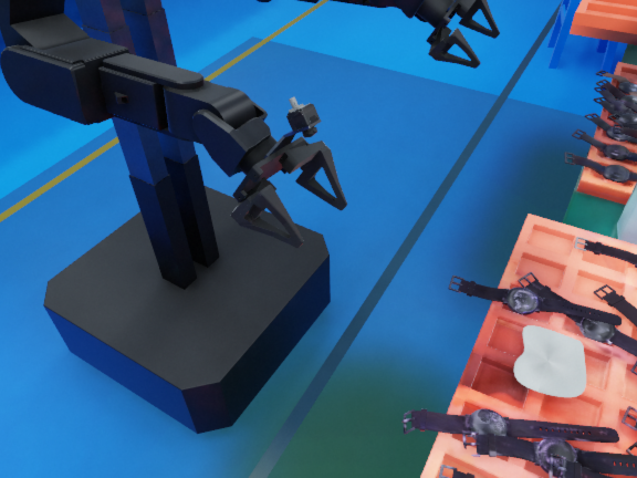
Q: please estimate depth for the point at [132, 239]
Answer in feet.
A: 5.3
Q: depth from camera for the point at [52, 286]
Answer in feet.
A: 4.9
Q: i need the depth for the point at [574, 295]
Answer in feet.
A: 2.5
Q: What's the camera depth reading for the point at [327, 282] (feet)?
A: 5.3
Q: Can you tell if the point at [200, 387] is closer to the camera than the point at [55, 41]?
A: No.
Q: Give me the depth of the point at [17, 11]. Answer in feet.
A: 2.5
